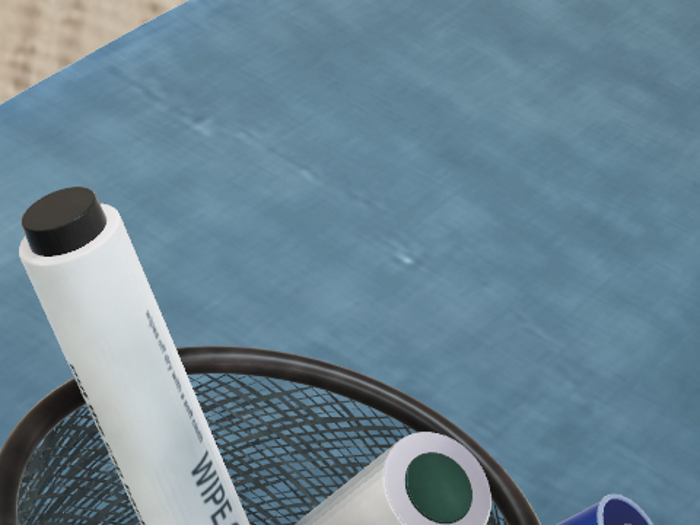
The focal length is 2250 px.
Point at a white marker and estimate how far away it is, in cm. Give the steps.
Pixel: (165, 486)
Opposite edges: (79, 388), (174, 348)
Size in the image = sqrt((174 - 79)^2 + (388 - 348)^2) = 103 px
True size ≈ 1.6 cm
Depth = focal length * true size / size in the image = 2250 * 1.6 / 103 = 35.0 cm
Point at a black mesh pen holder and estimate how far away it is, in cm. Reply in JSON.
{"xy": [289, 365], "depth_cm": 37.7}
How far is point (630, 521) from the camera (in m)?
0.31
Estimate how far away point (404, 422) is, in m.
0.38
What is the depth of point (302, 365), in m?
0.38
